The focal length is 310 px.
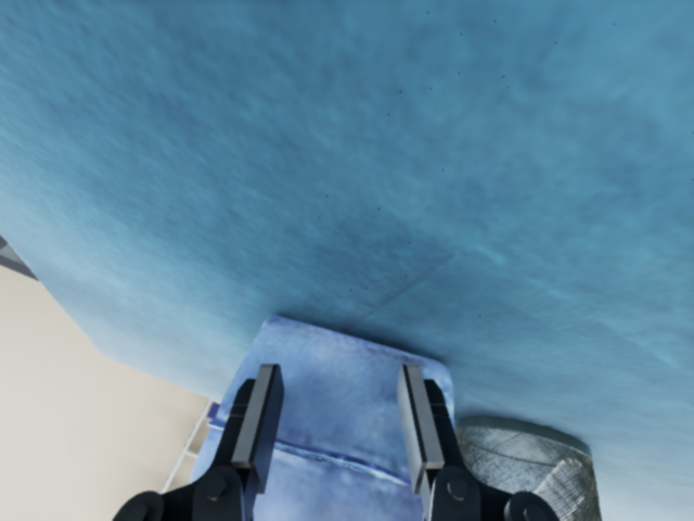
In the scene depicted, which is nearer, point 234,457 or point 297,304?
point 234,457

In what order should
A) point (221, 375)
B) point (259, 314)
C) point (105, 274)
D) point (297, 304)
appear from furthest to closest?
1. point (221, 375)
2. point (105, 274)
3. point (259, 314)
4. point (297, 304)

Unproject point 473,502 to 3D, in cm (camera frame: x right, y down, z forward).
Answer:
(3.3, 6.4, 8.2)

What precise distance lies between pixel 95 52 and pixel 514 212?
0.352ft

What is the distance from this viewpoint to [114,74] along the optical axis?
0.077m

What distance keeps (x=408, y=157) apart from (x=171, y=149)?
70mm

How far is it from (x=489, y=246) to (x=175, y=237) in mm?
123

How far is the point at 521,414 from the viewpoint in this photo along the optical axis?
0.183m

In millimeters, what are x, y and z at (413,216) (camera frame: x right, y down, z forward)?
(18, -12, 86)

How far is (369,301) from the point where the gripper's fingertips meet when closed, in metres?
0.036

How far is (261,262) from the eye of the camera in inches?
5.08

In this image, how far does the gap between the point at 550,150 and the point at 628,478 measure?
0.292 metres

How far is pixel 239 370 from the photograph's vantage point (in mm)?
139

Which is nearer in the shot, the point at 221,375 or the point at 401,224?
the point at 401,224

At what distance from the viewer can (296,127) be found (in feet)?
0.243

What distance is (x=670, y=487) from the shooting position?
0.214 metres

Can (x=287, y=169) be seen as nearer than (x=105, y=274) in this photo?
Yes

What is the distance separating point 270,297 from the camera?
15.4cm

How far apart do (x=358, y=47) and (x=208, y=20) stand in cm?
3.1

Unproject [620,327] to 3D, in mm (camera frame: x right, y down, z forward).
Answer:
(86, 21, 97)

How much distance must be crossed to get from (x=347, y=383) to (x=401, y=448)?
0.108 ft

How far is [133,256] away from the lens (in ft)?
0.532

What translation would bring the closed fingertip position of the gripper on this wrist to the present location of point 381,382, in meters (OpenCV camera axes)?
(0.018, 0.004, 0.015)

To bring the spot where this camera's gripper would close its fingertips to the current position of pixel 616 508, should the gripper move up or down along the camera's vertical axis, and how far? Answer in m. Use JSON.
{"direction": "down", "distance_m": 0.207}

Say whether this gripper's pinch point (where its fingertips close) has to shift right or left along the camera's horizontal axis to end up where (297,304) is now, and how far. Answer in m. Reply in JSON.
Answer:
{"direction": "left", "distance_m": 0.021}

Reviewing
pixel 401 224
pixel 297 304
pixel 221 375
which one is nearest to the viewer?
pixel 401 224

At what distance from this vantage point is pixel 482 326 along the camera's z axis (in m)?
0.120
